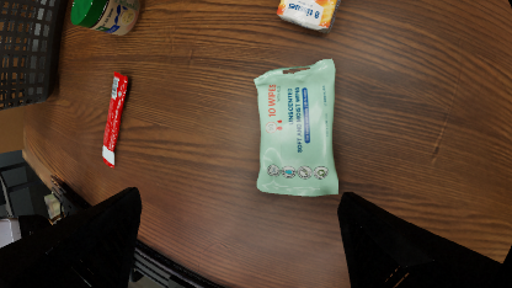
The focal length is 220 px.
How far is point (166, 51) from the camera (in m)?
0.251
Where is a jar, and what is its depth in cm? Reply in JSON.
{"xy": [126, 17], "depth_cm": 23.9}
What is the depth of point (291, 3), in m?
0.166
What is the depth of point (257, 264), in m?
0.248
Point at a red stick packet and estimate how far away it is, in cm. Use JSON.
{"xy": [117, 105], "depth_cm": 28.4}
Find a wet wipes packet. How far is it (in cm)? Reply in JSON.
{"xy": [296, 123], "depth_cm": 18.5}
